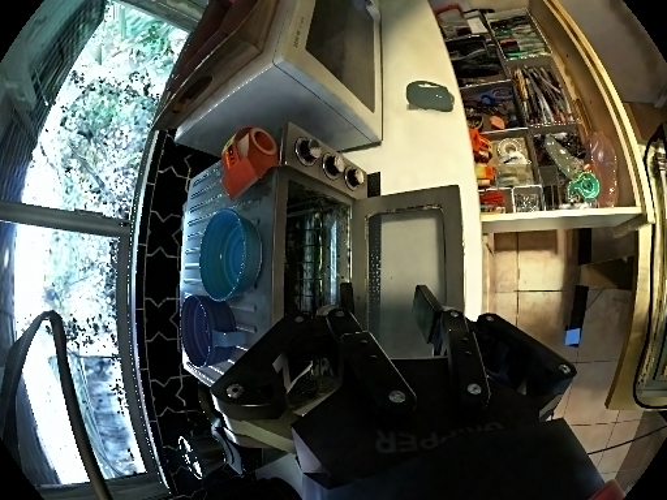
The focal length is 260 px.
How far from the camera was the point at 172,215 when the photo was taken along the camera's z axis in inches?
23.07

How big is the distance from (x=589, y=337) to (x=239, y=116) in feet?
5.218

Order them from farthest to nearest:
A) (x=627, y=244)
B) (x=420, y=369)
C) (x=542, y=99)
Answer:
(x=627, y=244) → (x=542, y=99) → (x=420, y=369)

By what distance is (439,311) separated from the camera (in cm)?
12.6

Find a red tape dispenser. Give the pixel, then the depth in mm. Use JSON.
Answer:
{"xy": [250, 159], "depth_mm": 281}

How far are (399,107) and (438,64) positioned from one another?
0.477 ft

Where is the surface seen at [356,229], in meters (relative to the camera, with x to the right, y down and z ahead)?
(0.040, -0.035, 0.458)

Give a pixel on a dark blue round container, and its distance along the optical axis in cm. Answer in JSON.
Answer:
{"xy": [197, 315], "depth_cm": 37.7}

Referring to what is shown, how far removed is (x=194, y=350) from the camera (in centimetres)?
35.2

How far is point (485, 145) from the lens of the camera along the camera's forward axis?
511mm

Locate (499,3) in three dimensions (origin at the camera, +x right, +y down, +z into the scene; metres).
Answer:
(0.540, -0.802, 0.456)

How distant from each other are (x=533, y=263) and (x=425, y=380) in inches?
52.05

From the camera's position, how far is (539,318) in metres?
0.963

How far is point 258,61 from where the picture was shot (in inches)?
12.33

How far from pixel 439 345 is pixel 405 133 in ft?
1.583

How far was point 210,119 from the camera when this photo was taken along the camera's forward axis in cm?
42.8

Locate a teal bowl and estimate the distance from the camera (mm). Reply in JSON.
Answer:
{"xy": [226, 258], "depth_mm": 362}

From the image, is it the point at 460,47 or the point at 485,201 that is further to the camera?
the point at 460,47

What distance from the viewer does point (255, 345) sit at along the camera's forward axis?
9.1 centimetres

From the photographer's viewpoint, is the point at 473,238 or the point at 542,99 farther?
the point at 542,99
